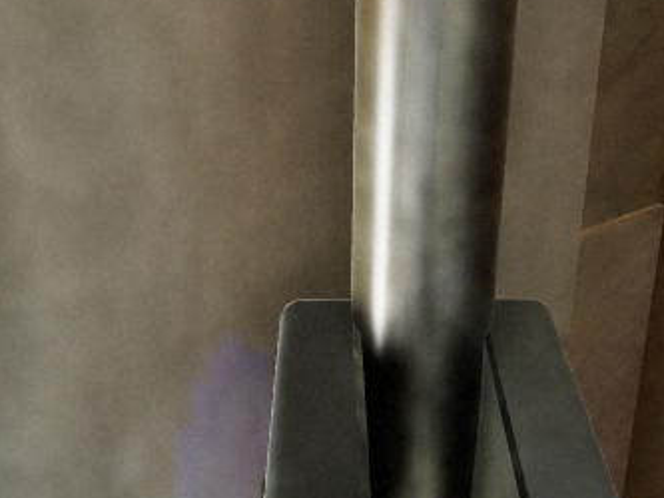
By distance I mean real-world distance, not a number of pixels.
How far does the spot at x=278, y=128 sit from the spot at x=124, y=319?
Answer:
2.6 cm.
Estimate, in the real 3D scene, the distance from the spot at x=479, y=277 to the spot at x=150, y=120.
(a) 2.3 cm
(b) 1.5 cm
(c) 3.5 cm
Answer:
(c)
what is distance between the spot at x=166, y=212 and the spot at x=190, y=8
Answer:
2.0 cm.
Say the depth of the spot at x=479, y=277.
(a) 0.9 cm
(b) 1.7 cm
(c) 3.3 cm
(d) 6.4 cm
Answer:
(d)
Find the distance between the spot at x=278, y=128 and the camera.
(a) 1.9 cm
(b) 19.5 cm
(c) 4.1 cm
(d) 9.0 cm
Answer:
(d)
